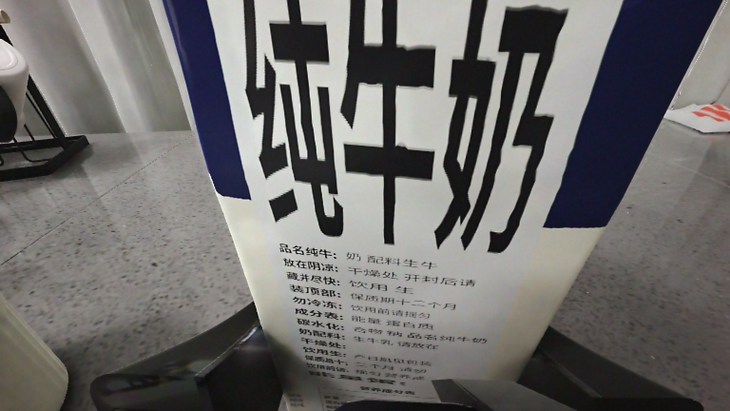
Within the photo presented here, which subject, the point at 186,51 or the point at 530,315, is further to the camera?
the point at 530,315

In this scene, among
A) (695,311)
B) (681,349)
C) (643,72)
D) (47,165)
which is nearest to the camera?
(643,72)

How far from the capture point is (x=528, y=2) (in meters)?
0.035

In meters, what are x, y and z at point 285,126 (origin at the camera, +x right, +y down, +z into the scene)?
(-0.013, -0.013, 0.049)

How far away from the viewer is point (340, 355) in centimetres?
8.2

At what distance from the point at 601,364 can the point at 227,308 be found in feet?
0.628

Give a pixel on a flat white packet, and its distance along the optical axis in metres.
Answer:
(716, 119), 0.473 metres

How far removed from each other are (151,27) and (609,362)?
72.3 cm

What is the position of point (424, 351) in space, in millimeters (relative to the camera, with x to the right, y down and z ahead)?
(15, 38, 77)

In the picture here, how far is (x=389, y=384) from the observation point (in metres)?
0.088

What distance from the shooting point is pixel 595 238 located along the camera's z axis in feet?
0.171

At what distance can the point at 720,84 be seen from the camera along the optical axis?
515mm

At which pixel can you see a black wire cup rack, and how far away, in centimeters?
(68, 146), 42.2 centimeters

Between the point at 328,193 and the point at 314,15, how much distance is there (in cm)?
2.8

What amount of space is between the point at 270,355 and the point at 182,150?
44.9cm

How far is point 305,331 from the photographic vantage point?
79 millimetres

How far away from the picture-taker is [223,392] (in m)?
0.062

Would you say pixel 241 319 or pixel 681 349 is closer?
pixel 241 319

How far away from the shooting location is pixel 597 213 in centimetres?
4.9
